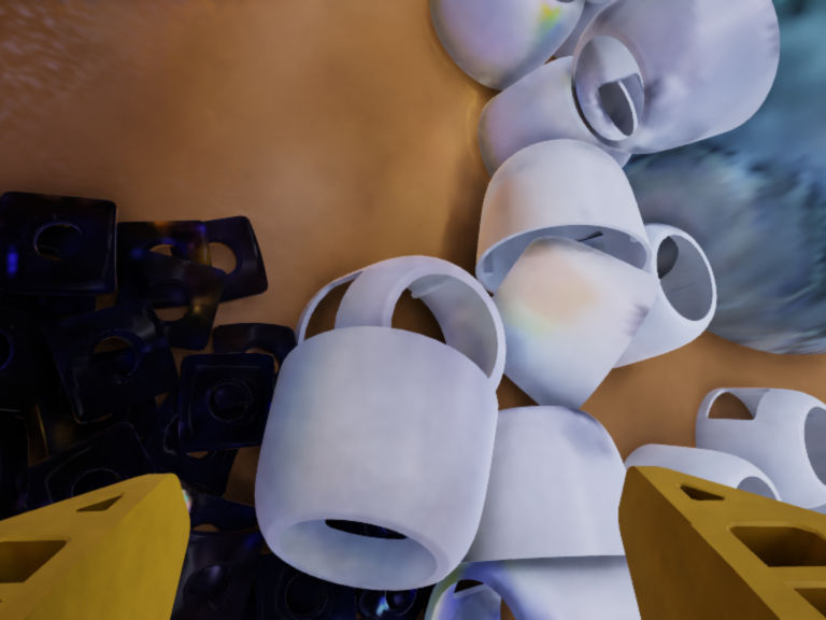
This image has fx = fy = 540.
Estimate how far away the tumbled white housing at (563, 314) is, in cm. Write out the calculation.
Real span ≈ 5.7 cm
Endpoints: (518, 386), (603, 253)
Span in the image = sqrt((603 - 518)^2 + (386 - 253)^2) = 158 px
Distance from the camera = focal length * real span / span in the image = 540 * 5.7 / 158 = 19.5 cm
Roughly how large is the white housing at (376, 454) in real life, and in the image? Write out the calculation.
Real span ≈ 7.4 cm
Endpoints: (350, 586), (401, 329)
Span in the image = sqrt((401 - 350)^2 + (586 - 329)^2) = 262 px
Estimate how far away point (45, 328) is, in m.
0.138
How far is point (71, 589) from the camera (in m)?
0.062
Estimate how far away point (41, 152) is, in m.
0.161
